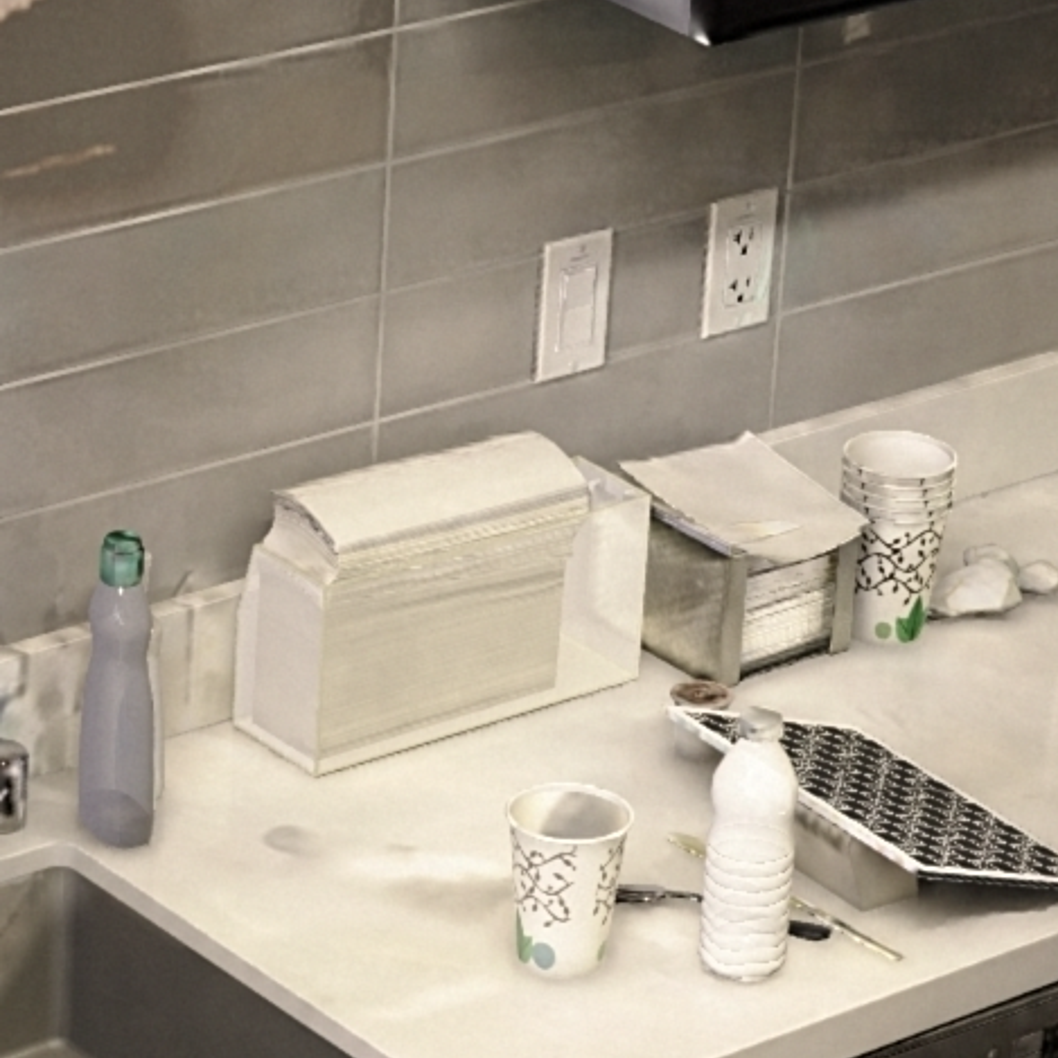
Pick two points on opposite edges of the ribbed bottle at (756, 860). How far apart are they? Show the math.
Physical span ≈ 6.0 cm
Endpoints: (706, 856), (793, 863)
Span in the image = sqrt((793 - 706)^2 + (863 - 856)^2) = 87 px
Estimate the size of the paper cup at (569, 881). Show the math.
Physical span ≈ 13.5 cm
Endpoints: (569, 782), (569, 979)
Span in the image = 979 - 782 = 197 px
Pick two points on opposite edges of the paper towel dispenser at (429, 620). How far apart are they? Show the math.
Physical span ≈ 32.6 cm
Endpoints: (234, 674), (645, 562)
Span in the image = sqrt((645 - 234)^2 + (674 - 562)^2) = 426 px
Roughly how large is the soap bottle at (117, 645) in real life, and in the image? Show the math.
Physical span ≈ 23.3 cm
Endpoints: (117, 530), (117, 848)
Span in the image = 848 - 530 = 318 px
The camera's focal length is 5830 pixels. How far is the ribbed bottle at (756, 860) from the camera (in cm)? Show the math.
Depth = focal length * physical span / span in the image = 5830 * 6.0 / 87 = 402.1 cm
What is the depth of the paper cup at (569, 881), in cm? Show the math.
Depth = focal length * physical span / span in the image = 5830 * 13.5 / 197 = 399.5 cm
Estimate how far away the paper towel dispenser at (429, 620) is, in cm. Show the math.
Depth = focal length * physical span / span in the image = 5830 * 32.6 / 426 = 446.1 cm
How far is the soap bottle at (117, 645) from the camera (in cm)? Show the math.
Depth = focal length * physical span / span in the image = 5830 * 23.3 / 318 = 427.2 cm
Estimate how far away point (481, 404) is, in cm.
440.0
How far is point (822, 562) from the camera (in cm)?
447.1
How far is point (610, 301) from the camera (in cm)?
445.2
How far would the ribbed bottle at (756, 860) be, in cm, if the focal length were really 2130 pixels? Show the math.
Depth = focal length * physical span / span in the image = 2130 * 6.0 / 87 = 146.9 cm
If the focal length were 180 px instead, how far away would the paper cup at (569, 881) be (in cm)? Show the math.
Depth = focal length * physical span / span in the image = 180 * 13.5 / 197 = 12.3 cm
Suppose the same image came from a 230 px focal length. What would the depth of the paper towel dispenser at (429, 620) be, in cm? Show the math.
Depth = focal length * physical span / span in the image = 230 * 32.6 / 426 = 17.6 cm
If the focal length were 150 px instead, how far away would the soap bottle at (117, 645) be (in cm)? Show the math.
Depth = focal length * physical span / span in the image = 150 * 23.3 / 318 = 11.0 cm
